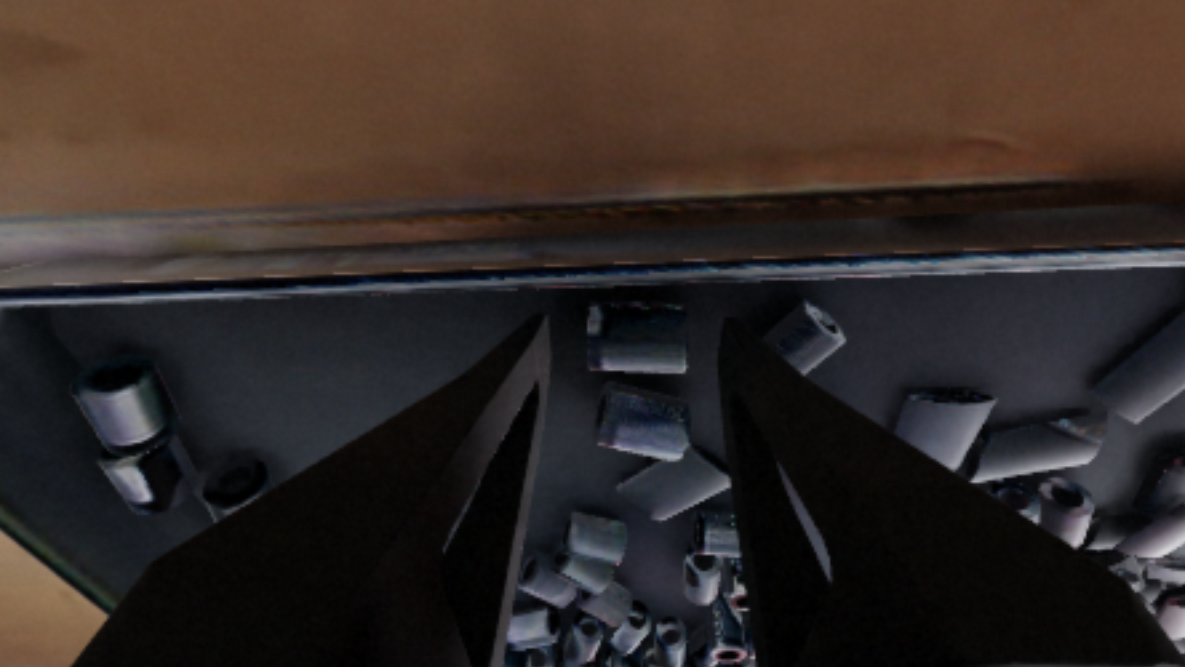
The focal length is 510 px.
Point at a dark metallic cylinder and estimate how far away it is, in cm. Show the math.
Position in the image: (612, 334)
Edges: (587, 337), (688, 337)
Size in pixels = 688 - 587 = 101 px
Real size: about 2.2 cm
Distance = focal length * real size / size in pixels = 510 * 2.2 / 101 = 11.1 cm
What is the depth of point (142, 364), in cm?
13.2
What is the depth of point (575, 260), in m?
0.101
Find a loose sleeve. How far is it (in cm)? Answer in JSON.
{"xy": [1087, 438], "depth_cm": 14.0}
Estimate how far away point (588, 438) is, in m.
0.151
